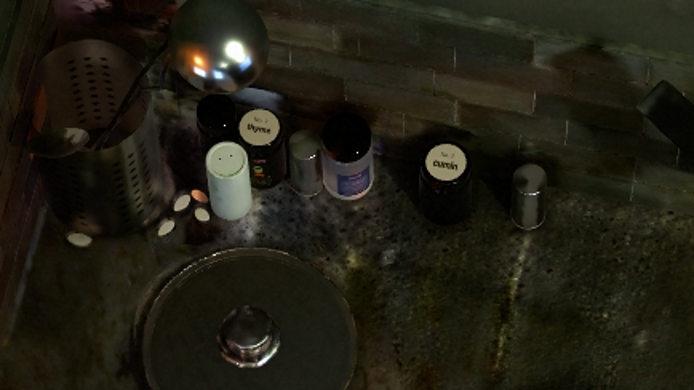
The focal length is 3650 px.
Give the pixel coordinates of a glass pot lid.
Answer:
(287,326)

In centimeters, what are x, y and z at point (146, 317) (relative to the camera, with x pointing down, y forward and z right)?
(11.0, 329.0, -18.1)

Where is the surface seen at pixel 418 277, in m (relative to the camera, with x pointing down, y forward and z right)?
(0.075, 3.301, 0.064)

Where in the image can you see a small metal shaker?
(522, 191)

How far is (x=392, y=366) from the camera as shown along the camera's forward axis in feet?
10.71

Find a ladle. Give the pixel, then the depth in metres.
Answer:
[219,37], 3.076 metres

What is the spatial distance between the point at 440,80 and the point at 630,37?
207 millimetres

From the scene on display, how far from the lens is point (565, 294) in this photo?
3.29 meters

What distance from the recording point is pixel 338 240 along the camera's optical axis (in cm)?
331.7

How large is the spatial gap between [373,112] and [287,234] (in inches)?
5.61

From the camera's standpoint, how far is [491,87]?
3.18m

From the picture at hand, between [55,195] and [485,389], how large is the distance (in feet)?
1.39

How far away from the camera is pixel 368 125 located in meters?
3.26

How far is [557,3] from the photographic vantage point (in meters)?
3.03

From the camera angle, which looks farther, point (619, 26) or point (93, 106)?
point (93, 106)

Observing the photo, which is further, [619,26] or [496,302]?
[496,302]

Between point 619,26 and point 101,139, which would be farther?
point 101,139

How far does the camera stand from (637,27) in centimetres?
303.8

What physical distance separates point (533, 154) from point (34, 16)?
1.540 feet

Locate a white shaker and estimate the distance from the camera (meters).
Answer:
(237, 202), 3.294 meters

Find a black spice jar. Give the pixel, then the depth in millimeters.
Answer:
(267, 146), 3260 millimeters

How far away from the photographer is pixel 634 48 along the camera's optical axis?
120.60 inches
